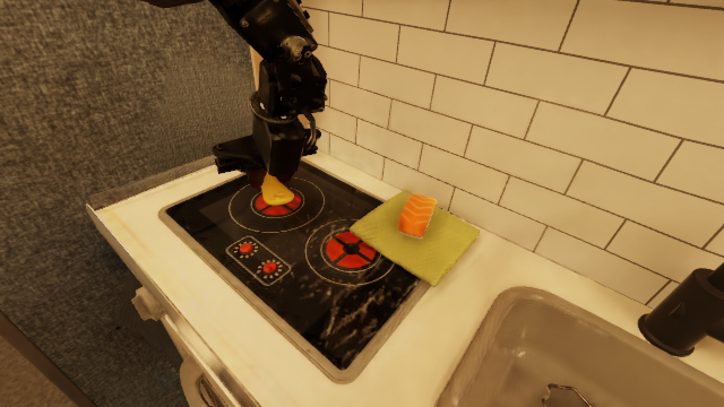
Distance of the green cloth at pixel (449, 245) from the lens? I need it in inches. Somewhere near 12.8 in.
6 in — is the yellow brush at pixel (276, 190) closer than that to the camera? no
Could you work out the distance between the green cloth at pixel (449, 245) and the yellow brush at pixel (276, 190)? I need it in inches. Just about 7.3 in.
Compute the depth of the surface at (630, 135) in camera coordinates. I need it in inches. Looks like 9.5 in.
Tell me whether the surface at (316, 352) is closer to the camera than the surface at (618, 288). yes
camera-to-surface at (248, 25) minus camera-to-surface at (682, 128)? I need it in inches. My estimate is -1.8 in.
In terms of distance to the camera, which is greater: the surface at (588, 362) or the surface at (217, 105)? That's the surface at (217, 105).
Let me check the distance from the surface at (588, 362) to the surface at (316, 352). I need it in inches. I'd say 9.4 in.
